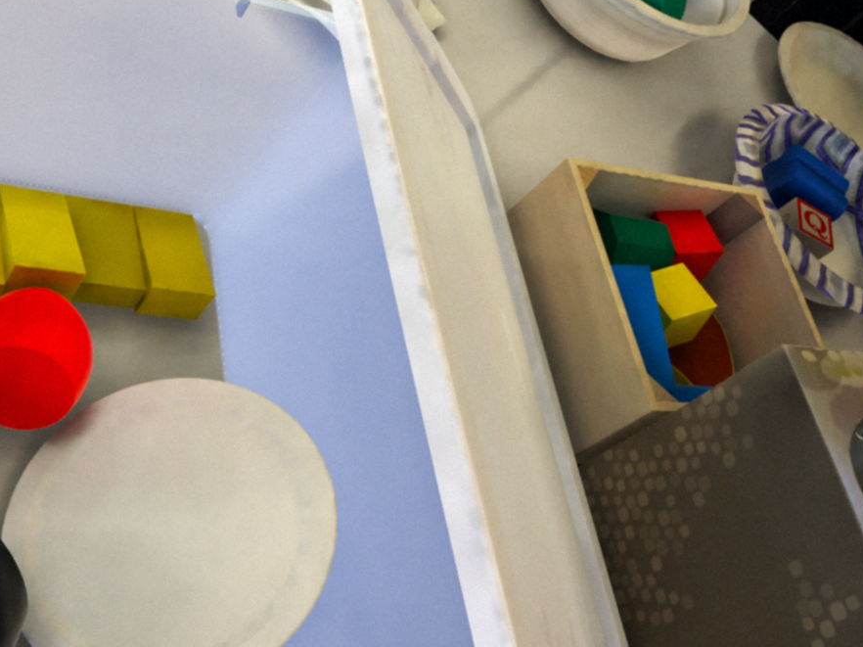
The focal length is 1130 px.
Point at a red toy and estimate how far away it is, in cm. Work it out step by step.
Position in the image: (32, 328)
Opposite edges: (26, 288), (26, 429)
Span in pixels = 429 - 288 = 141 px
Physical span ≈ 4.9 cm
Depth = focal length × physical span / span in pixels = 1130 × 4.9 / 141 = 39.3 cm
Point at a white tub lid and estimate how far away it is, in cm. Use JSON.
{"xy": [430, 221], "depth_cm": 40.9}
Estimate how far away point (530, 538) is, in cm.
38.7
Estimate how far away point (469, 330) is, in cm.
40.9
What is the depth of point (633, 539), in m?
0.480
